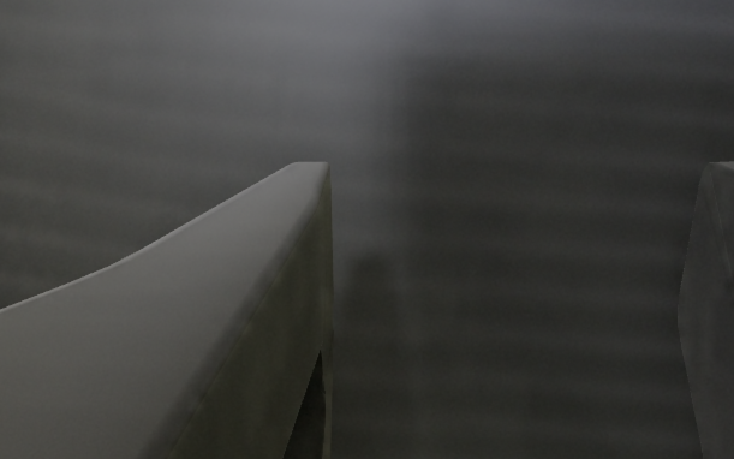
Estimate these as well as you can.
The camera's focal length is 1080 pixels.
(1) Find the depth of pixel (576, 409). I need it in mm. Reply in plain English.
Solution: The z-distance from the camera to pixel (576, 409) is 135 millimetres.
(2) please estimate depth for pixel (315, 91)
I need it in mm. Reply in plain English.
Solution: The camera sees pixel (315, 91) at a depth of 131 millimetres.
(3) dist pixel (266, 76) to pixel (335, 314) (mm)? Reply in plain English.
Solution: The distance from pixel (266, 76) to pixel (335, 314) is 30 millimetres.
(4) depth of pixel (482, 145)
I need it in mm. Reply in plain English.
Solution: Pixel (482, 145) is at a depth of 131 millimetres.
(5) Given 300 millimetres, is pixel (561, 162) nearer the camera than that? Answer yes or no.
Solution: yes
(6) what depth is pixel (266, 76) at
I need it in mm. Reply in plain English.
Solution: The distance from the camera to pixel (266, 76) is 131 millimetres.
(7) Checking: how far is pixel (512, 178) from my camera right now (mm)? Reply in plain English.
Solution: Seen from the camera, pixel (512, 178) lies at a depth of 132 millimetres.
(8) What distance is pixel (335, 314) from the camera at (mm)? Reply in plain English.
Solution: The depth of pixel (335, 314) is 134 millimetres.
